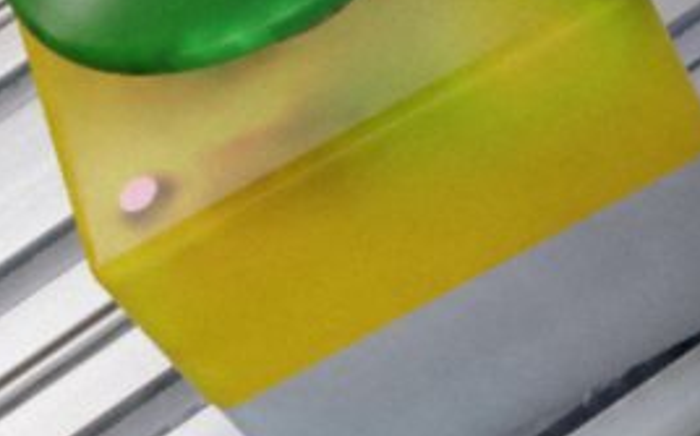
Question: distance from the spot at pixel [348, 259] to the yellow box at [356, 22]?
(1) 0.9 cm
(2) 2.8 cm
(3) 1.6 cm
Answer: (2) 2.8 cm

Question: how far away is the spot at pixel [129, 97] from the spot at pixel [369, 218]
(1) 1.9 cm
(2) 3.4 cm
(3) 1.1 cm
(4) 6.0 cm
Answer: (2) 3.4 cm

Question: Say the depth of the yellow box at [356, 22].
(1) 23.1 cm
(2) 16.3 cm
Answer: (1) 23.1 cm

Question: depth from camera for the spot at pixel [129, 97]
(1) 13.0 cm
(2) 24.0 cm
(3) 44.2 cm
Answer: (2) 24.0 cm

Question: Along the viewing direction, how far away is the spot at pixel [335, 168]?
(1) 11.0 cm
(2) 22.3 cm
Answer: (2) 22.3 cm

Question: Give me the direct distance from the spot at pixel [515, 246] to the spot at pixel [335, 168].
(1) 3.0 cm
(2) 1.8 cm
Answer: (1) 3.0 cm

